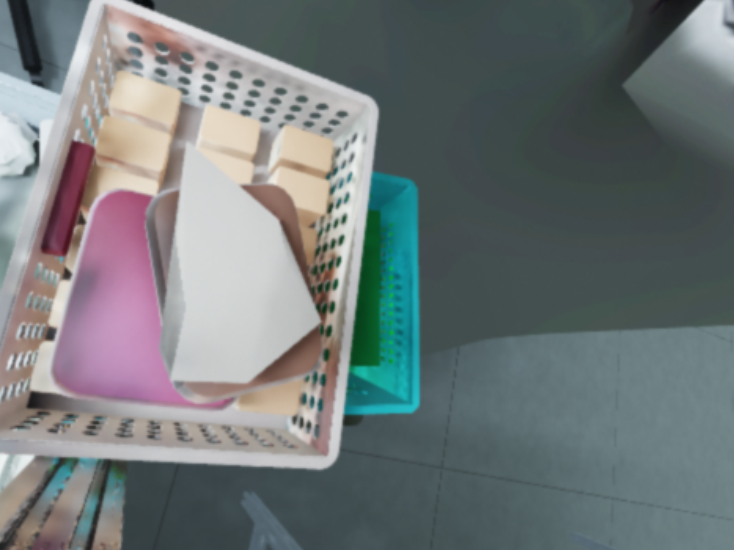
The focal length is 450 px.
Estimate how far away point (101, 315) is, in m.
0.23
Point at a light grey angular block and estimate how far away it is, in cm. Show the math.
Pixel: (253, 313)
Edge pixels: (171, 259), (303, 277)
Size in the image = √((303 - 171)² + (277 - 259)²) = 133 px
True size ≈ 6.2 cm
Depth = focal length · true size / size in the image = 450 · 6.2 / 133 = 21.0 cm
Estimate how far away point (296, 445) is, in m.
0.30
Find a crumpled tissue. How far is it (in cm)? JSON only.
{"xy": [5, 139], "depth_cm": 39.2}
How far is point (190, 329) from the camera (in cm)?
19.3
